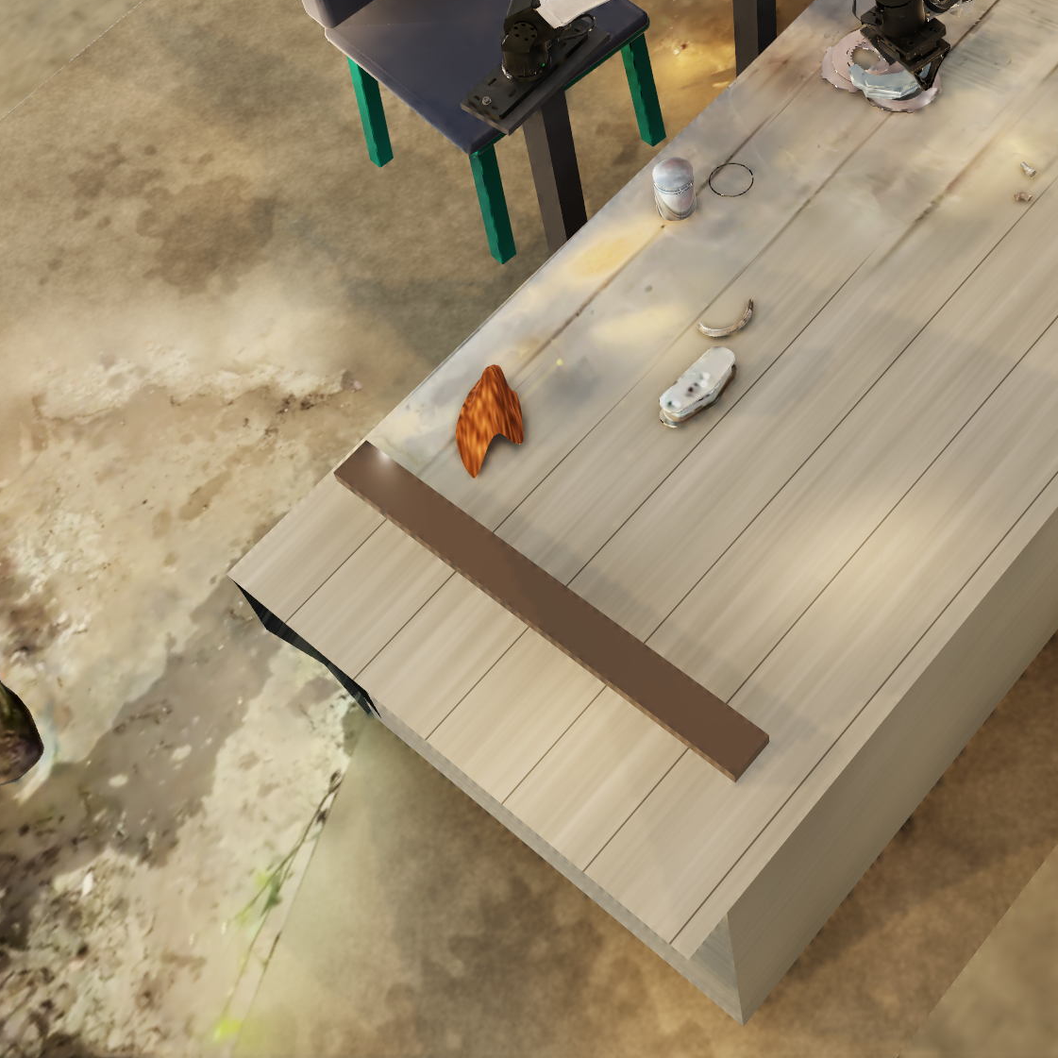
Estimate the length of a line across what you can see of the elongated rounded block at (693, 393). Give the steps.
Physical span: about 12.1 cm
Edges: (663, 423), (734, 355)
Apparent span = sqrt((734 - 663)^2 + (423 - 355)^2) = 98 px
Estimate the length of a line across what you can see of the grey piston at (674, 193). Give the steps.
Physical span: about 8.6 cm
Edges: (671, 156), (677, 220)
Apparent span = sqrt((677 - 671)^2 + (220 - 156)^2) = 64 px
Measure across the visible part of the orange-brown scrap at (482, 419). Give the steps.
Physical span: about 9.6 cm
Edges: (455, 440), (517, 395)
Apparent span = sqrt((517 - 455)^2 + (440 - 395)^2) = 77 px
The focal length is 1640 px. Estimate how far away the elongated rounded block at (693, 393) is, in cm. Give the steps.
Distance = focal length * physical span / apparent span = 1640 * 12.1 / 98 = 202.5 cm
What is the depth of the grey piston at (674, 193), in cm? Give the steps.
Distance = focal length * physical span / apparent span = 1640 * 8.6 / 64 = 220.4 cm
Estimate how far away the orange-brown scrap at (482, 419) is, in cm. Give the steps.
Distance = focal length * physical span / apparent span = 1640 * 9.6 / 77 = 204.5 cm
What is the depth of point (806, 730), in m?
1.80
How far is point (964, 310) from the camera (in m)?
2.04
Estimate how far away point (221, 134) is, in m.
3.33
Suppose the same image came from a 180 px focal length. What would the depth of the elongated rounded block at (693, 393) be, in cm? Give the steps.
Distance = focal length * physical span / apparent span = 180 * 12.1 / 98 = 22.2 cm
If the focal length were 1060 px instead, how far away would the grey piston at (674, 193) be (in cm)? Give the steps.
Distance = focal length * physical span / apparent span = 1060 * 8.6 / 64 = 142.4 cm
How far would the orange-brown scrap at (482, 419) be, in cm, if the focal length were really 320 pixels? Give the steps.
Distance = focal length * physical span / apparent span = 320 * 9.6 / 77 = 39.9 cm
